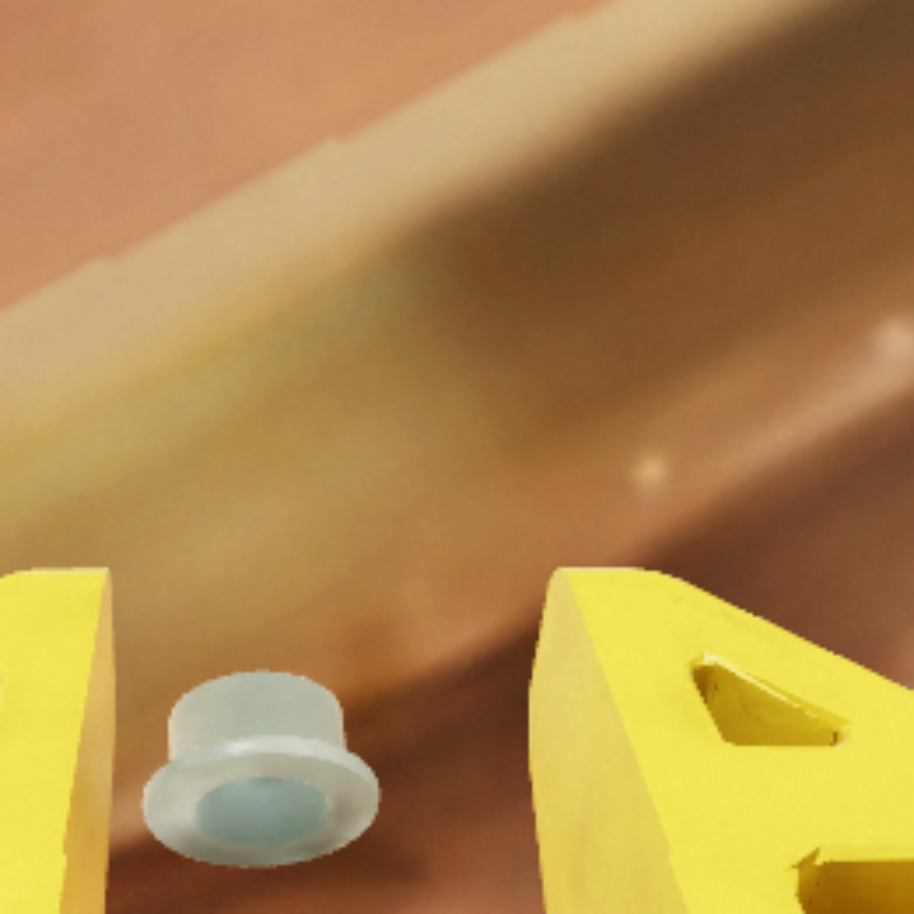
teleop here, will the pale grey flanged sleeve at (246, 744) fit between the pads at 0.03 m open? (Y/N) Y.
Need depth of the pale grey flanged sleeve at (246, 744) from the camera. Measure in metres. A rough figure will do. Maybe 0.12 m.
